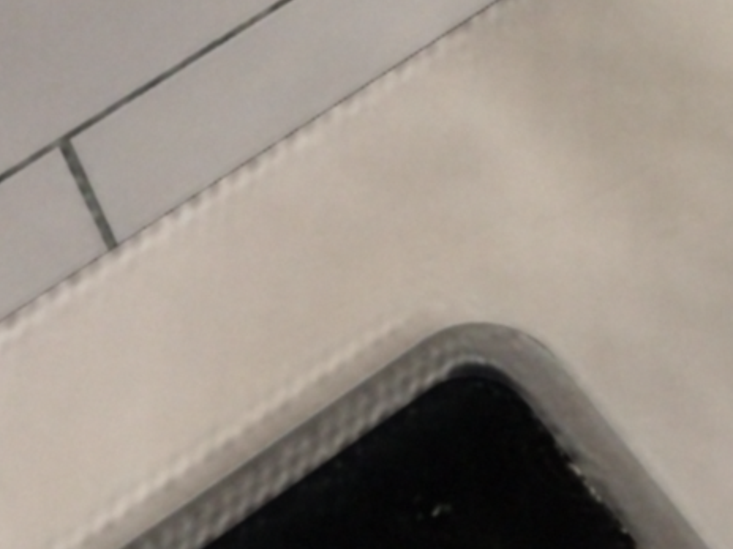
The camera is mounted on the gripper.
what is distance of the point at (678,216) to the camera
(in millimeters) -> 205 mm
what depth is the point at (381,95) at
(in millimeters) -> 211 mm
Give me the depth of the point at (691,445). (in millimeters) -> 193 mm
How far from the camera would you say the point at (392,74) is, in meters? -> 0.212 m
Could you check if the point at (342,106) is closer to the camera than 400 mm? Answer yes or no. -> Yes
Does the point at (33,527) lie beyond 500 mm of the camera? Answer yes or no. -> No
